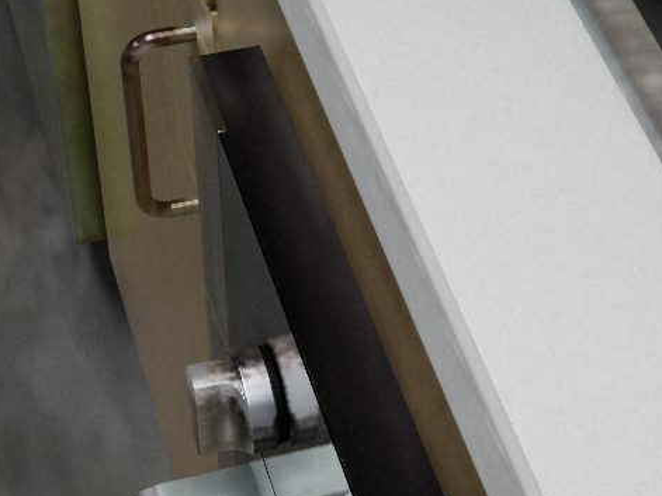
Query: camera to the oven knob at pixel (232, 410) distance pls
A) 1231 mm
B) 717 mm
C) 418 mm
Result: B
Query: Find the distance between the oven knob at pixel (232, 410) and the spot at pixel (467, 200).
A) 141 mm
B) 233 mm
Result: B
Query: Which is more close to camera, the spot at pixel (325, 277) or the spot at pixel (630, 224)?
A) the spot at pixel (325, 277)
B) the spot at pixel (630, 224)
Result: B
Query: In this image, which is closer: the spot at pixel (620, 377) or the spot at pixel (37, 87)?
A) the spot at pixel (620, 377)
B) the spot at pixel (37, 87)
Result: A
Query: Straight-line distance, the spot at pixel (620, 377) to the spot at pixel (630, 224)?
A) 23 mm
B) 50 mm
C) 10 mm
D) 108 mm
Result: B
